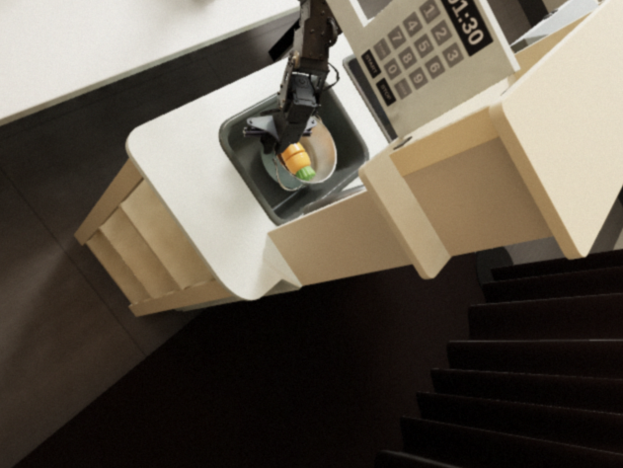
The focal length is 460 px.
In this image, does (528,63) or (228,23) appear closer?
(528,63)

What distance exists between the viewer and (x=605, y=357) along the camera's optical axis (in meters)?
1.173

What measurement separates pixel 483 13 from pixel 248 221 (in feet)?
1.280

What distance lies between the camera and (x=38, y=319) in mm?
935

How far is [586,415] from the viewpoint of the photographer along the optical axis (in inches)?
41.14

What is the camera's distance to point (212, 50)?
1302 millimetres

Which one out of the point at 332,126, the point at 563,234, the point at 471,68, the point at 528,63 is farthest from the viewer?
the point at 332,126

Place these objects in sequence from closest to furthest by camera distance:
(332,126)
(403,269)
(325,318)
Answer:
1. (332,126)
2. (325,318)
3. (403,269)

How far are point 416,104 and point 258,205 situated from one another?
0.983ft

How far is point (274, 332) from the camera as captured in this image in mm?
1227

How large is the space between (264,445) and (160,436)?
0.266m

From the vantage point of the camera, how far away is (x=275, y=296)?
125.0 cm

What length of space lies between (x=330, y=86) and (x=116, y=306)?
0.742 meters

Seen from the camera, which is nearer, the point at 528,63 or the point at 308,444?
the point at 528,63

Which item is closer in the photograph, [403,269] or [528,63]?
[528,63]

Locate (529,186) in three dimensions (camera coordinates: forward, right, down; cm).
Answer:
(30.1, 14.4, -3.2)

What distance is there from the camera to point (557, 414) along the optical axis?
3.603ft

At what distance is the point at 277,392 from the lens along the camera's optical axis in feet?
3.925

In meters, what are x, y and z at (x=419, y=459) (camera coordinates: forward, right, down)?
(1.238, 0.292, 0.612)

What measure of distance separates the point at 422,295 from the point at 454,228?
120.4 centimetres

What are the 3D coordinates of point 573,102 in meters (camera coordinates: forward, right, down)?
(0.346, 0.199, -0.100)

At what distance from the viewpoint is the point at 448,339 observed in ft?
5.271

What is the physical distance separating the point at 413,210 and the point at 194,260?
0.453 metres
